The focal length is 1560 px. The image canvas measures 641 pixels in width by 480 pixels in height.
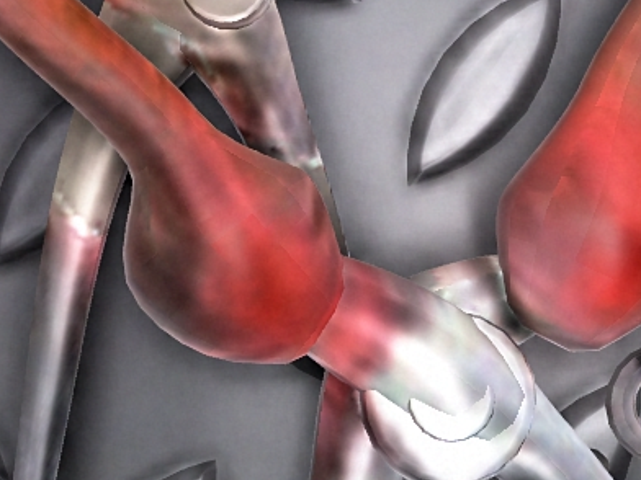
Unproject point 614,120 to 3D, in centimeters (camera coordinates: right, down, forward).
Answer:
(2.9, -1.2, 15.5)

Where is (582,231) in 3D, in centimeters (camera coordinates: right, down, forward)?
(2.5, -0.1, 15.0)

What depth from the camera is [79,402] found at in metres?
0.178

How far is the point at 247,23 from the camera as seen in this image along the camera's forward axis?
16.8 cm

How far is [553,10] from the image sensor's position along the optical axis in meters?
0.178

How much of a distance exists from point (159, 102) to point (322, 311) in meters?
0.026

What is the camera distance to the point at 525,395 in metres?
0.155

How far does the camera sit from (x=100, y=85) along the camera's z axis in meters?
0.154

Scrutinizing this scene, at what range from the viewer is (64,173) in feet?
0.568

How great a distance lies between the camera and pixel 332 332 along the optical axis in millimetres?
154

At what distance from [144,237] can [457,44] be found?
1.90 inches

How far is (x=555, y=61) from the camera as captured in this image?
0.585 ft
